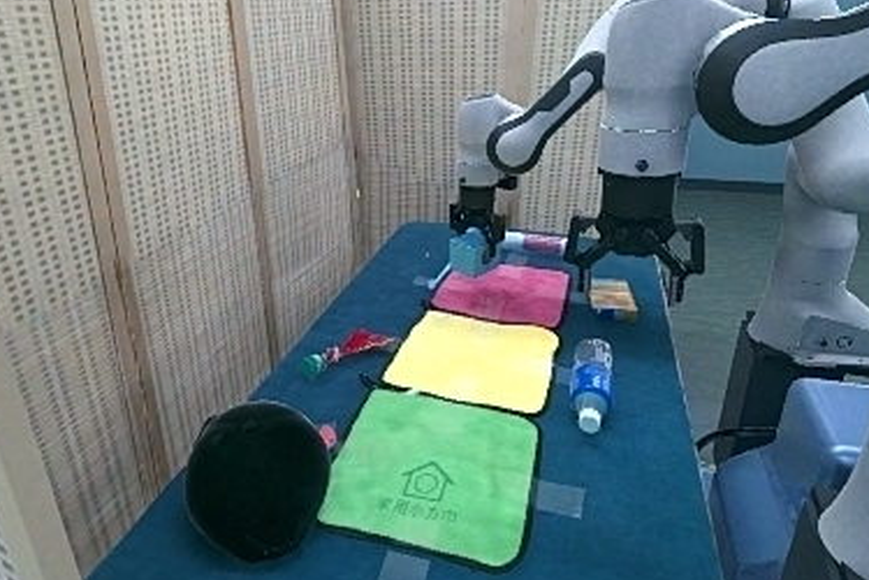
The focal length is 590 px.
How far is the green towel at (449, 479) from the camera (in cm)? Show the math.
Real size ~ 35.3 cm
Edges: (336, 450), (581, 515)
Size in the image = sqrt((581 - 336)**2 + (515 - 450)**2) = 253 px
Distance = focal length * real size / size in the image = 590 * 35.3 / 253 = 82.3 cm
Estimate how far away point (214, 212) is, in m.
1.32
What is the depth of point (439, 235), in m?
1.69
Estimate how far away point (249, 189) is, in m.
1.45
